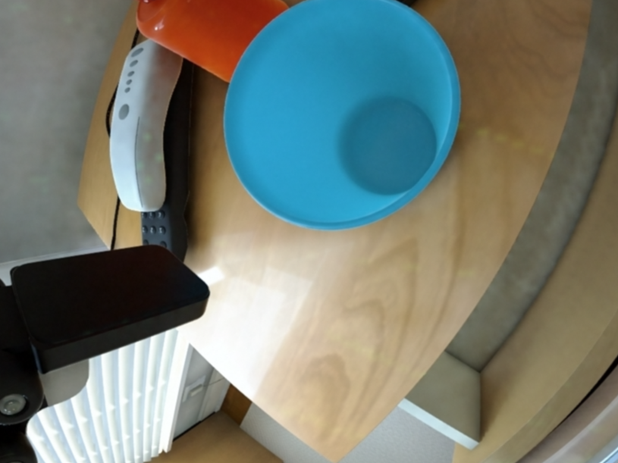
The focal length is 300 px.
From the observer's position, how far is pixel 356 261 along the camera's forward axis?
0.564ft

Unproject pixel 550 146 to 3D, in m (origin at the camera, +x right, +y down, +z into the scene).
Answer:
(0.123, -0.044, 0.115)

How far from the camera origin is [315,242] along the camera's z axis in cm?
18.4

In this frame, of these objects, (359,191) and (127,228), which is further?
(127,228)

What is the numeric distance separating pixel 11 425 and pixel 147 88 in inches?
8.01

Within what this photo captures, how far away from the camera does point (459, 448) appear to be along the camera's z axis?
0.752 ft

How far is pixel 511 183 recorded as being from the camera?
0.420 feet

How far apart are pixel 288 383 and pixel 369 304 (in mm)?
92

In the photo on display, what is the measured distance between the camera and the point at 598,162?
0.774ft

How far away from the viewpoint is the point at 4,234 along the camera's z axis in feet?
0.966

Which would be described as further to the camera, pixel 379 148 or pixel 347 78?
pixel 379 148

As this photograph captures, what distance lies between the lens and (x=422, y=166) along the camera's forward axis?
14.6 centimetres

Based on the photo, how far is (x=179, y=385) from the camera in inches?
30.60

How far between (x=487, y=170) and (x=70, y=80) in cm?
49.2

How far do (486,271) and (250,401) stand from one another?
148.6cm

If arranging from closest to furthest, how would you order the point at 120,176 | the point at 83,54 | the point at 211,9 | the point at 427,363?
the point at 211,9, the point at 427,363, the point at 120,176, the point at 83,54

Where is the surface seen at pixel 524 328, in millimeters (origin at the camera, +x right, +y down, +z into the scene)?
(252, 110, 277)
